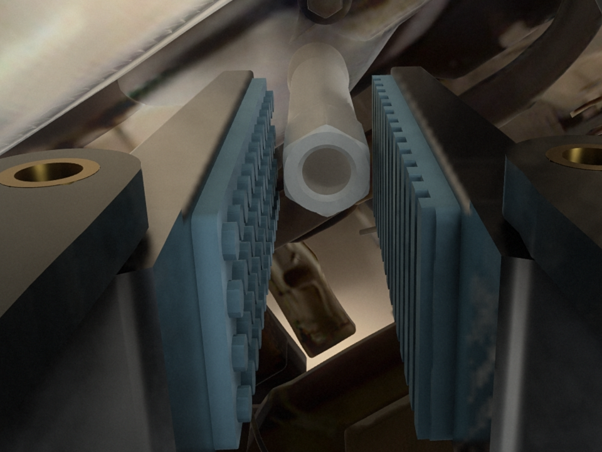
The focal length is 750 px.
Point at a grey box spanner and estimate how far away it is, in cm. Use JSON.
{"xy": [336, 142], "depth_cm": 9.8}
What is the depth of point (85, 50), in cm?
11.9
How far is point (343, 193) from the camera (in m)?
0.10
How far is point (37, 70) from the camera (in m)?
0.12
